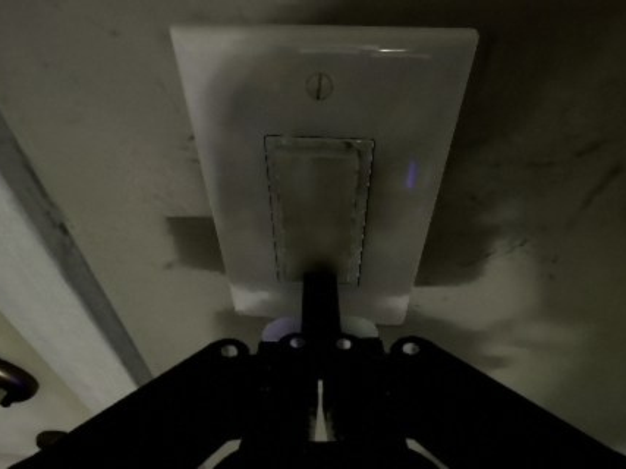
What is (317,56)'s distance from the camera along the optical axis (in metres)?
0.10

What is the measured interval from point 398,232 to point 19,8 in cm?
12.9

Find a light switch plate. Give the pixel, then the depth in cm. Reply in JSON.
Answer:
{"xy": [356, 82], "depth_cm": 10.1}

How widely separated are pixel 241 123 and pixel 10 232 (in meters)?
0.10

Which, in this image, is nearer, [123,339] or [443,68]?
[443,68]

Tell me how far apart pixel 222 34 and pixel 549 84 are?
88mm

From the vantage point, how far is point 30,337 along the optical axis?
208 millimetres

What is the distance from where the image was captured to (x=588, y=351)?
0.18 m

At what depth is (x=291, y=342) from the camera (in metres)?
0.11

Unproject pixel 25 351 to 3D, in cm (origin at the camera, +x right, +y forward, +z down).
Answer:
(-19.0, 25.2, 7.7)

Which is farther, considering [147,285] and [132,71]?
[147,285]

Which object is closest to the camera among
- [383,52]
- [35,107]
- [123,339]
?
[383,52]

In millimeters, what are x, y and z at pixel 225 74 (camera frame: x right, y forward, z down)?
(-24, 102, -43)

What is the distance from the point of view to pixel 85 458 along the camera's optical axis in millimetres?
74

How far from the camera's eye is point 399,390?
0.326 ft

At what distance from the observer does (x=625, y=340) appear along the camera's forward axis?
6.82 inches

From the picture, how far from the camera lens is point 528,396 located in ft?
0.70

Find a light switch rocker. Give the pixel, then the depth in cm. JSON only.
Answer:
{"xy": [311, 222], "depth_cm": 13.2}

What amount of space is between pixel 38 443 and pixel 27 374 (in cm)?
14.0
